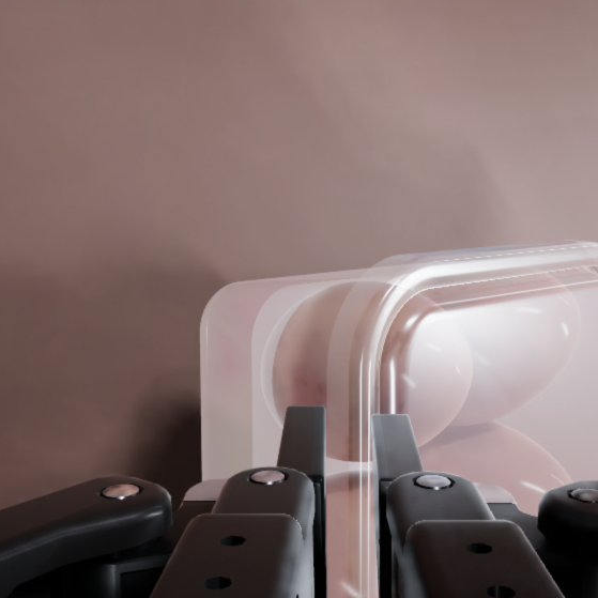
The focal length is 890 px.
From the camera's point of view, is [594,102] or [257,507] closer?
[257,507]

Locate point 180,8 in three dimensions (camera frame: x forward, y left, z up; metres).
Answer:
(0.223, 0.030, 0.073)

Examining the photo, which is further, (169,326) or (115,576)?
(169,326)

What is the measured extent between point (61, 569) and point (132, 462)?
0.374 ft

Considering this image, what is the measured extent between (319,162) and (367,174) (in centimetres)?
2.1

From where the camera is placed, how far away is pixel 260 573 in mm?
79

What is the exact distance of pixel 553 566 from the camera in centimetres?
10.3

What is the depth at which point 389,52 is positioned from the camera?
276mm

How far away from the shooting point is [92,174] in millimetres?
211

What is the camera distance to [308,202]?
0.847ft

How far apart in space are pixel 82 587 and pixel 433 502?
1.66 inches

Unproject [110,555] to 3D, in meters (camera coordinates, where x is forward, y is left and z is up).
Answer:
(0.106, 0.022, -0.030)

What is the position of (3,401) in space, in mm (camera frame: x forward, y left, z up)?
(202, 65, -23)

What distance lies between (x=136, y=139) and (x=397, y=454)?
0.12 meters

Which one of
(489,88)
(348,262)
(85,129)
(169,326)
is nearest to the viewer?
(85,129)

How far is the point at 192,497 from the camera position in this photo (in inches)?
4.89

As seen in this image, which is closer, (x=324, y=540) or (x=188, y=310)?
(x=324, y=540)

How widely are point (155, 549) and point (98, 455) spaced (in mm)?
115

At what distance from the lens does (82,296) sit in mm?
212

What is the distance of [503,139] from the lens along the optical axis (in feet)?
1.05

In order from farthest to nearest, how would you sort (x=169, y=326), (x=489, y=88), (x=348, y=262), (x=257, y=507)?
(x=489, y=88) > (x=348, y=262) > (x=169, y=326) > (x=257, y=507)

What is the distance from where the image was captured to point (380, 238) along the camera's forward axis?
28.0 centimetres

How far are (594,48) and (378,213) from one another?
0.482 ft
